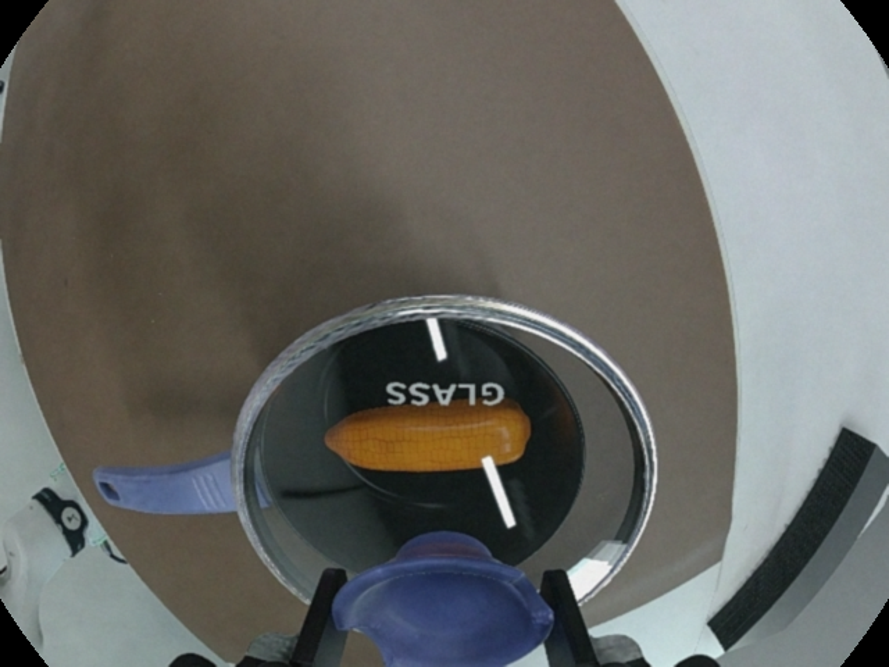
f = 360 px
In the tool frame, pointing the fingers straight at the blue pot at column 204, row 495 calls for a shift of 14.6 centimeters to the left and 2.9 centimeters down.
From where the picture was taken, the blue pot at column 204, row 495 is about 16.7 centimeters away.
